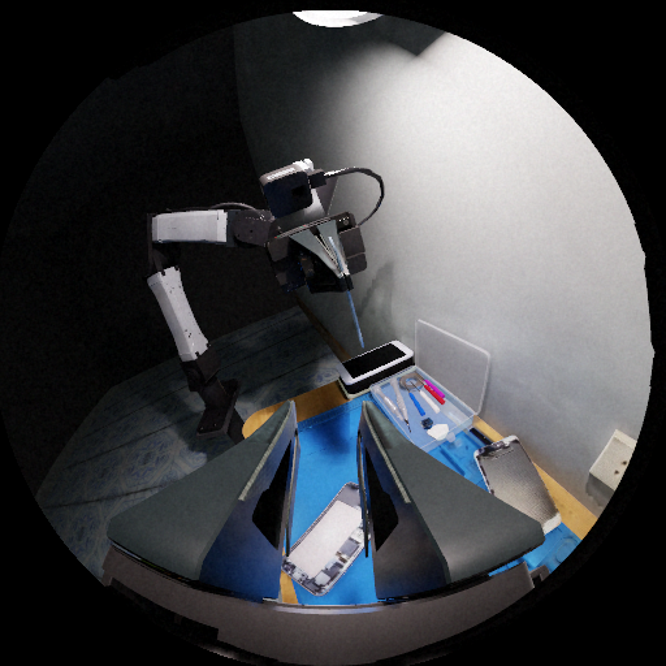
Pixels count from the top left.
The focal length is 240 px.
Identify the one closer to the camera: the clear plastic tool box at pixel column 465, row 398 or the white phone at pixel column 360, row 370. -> the clear plastic tool box
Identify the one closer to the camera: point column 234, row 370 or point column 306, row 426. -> point column 306, row 426
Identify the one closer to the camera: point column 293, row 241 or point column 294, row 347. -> point column 293, row 241
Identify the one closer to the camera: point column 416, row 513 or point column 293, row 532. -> point column 416, row 513
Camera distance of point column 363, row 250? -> 251 mm
